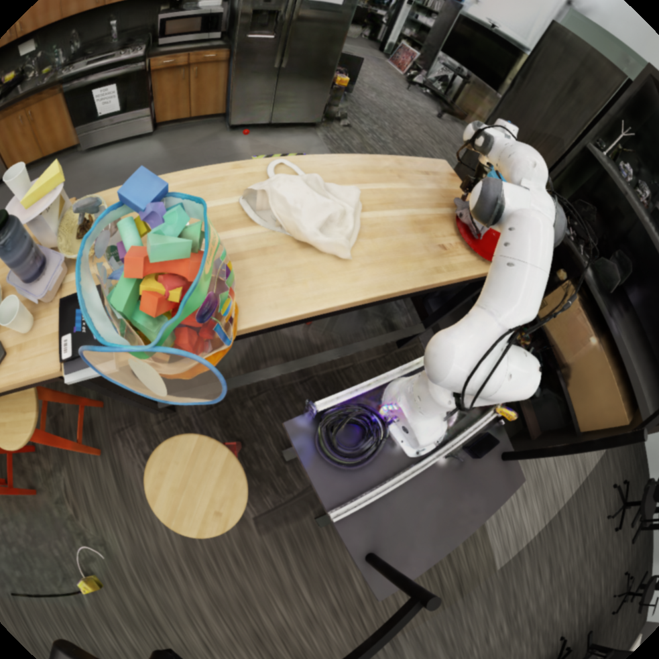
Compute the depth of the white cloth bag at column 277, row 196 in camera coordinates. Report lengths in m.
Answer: 0.722 metres
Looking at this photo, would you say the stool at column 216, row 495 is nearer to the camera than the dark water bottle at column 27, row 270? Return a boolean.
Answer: false
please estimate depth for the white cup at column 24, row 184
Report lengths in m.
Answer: 0.448 metres
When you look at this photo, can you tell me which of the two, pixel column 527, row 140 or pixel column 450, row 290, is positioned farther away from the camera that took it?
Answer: pixel column 450, row 290
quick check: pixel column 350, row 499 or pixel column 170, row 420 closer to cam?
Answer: pixel column 350, row 499
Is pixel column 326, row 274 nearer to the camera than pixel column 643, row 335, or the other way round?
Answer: pixel column 326, row 274
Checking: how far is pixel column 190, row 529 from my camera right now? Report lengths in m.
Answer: 0.724 metres
